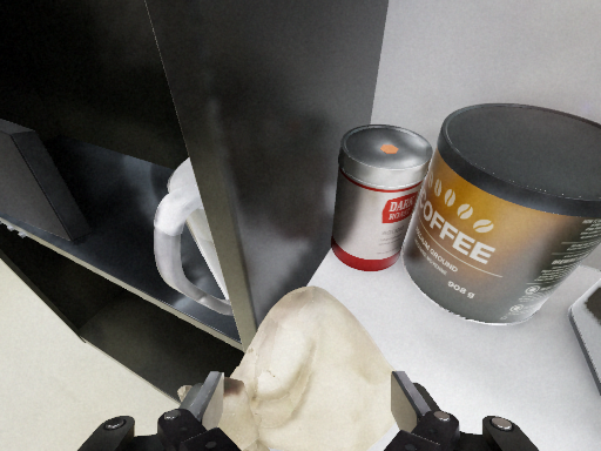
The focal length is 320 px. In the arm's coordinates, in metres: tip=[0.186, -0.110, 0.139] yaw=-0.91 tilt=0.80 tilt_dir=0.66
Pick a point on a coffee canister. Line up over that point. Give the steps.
Coffee canister: pixel (485, 247)
Spot straight below the gripper: (304, 416)
Offset right in the image ~ 0.154 m
Offset up in the image ~ 0.113 m
Image right, in the arm's axes = (cos(yaw), sin(yaw)) = (cos(-0.91), sin(-0.91)) = (0.614, -0.790)
Image up, in the arm's axes = (-sin(yaw), cos(yaw)) = (0.790, 0.614)
Move = offset right * image right + offset up * image up = 0.154 * (0.614, -0.790) + 0.113 * (0.790, 0.614) = (0.184, -0.052) m
Goal = tip + move = (0.186, -0.110) + (0.184, -0.052) = (0.370, -0.162) m
Length of the move = sqrt(0.184**2 + (-0.052)**2) = 0.191 m
Already lined up (within 0.02 m)? 0.191 >= 0.02, so no
